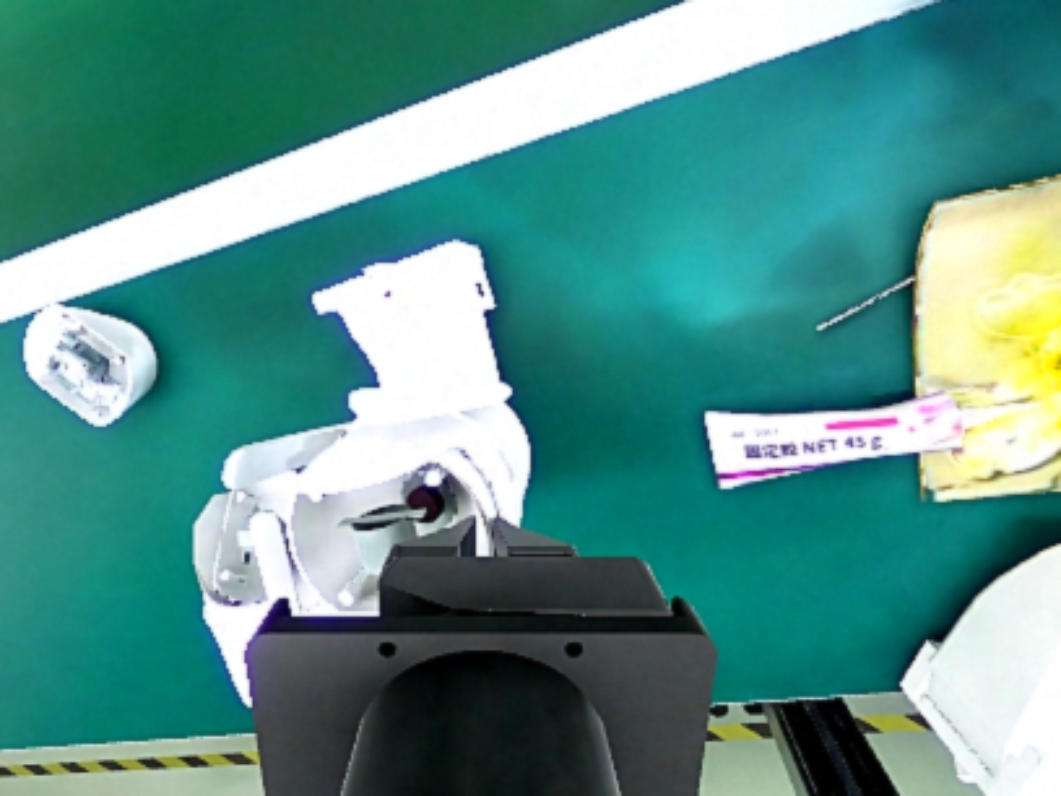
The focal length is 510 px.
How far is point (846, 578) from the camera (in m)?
0.334
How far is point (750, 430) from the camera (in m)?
0.309
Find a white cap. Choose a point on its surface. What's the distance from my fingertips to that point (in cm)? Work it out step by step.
Where the fingertips would meet: pixel (484, 535), depth ≈ 21.6 cm
White cap: pixel (123, 357), depth ≈ 36.2 cm
Forward = object depth - fingertip depth = 36.2 - 21.6 = 14.6 cm
Right of the fingertips ≈ -25.5 cm
Down from the fingertips ≈ -8.5 cm
Distance = √(forward² + right² + down²) = √(14.6² + (-25.5)² + (-8.5)²) = 30.6 cm
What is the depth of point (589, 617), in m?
0.114
